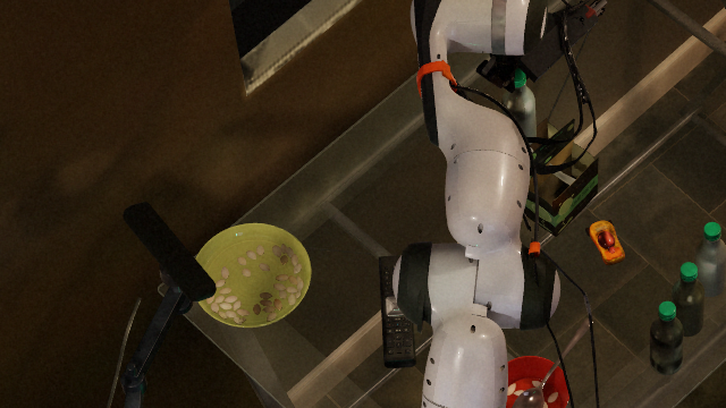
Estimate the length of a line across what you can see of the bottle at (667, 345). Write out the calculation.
Physical size ≈ 4.8 cm
Endpoints: (650, 345), (682, 345)
Size in pixels = 682 - 650 = 32 px
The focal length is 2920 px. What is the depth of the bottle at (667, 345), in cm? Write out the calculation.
Distance from the camera = focal length · physical size / size in pixels = 2920 · 4.8 / 32 = 438.0 cm
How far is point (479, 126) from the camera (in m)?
3.84
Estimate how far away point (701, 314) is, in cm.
437.3
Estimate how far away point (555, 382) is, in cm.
437.5
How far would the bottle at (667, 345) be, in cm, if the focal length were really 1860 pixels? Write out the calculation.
Distance from the camera = focal length · physical size / size in pixels = 1860 · 4.8 / 32 = 279.0 cm
